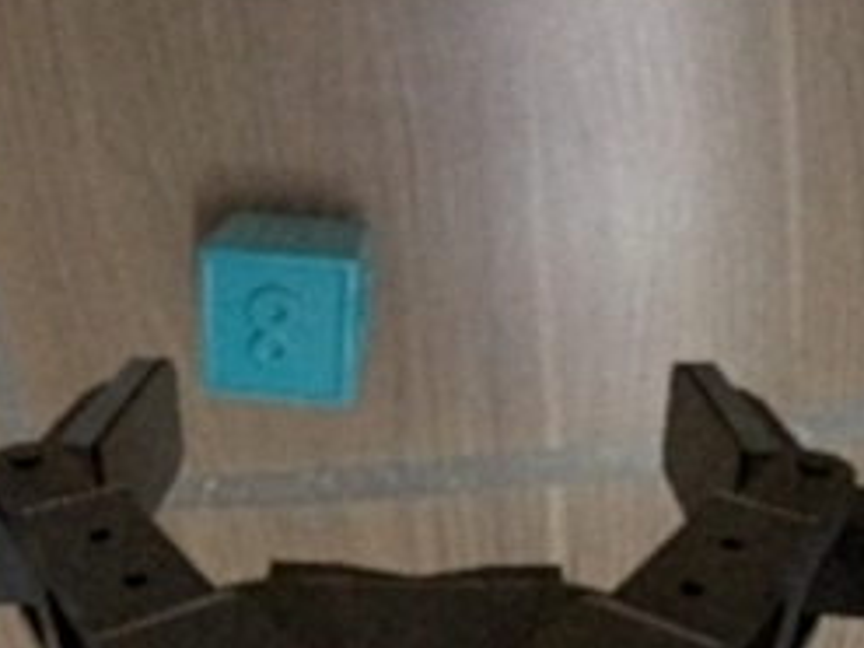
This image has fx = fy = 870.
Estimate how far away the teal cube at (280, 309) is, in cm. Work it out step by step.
Actual span: about 6.8 cm
Opposite edges: (274, 399), (288, 217)
Span in pixels = sqrt((288 - 274)^2 + (399 - 217)^2) = 183 px
Distance from the camera = focal length * actual span / span in pixels = 870 * 6.8 / 183 = 32.3 cm
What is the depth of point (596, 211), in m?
0.33
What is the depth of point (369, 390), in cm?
35.7
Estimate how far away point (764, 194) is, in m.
0.33
